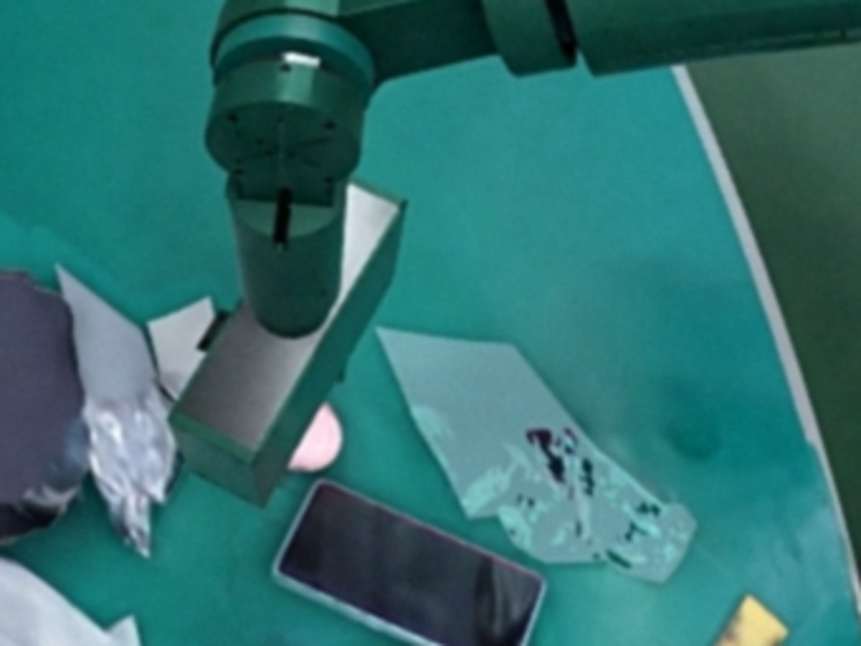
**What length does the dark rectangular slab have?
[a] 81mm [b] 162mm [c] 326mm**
b

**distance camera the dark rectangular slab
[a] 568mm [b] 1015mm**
a

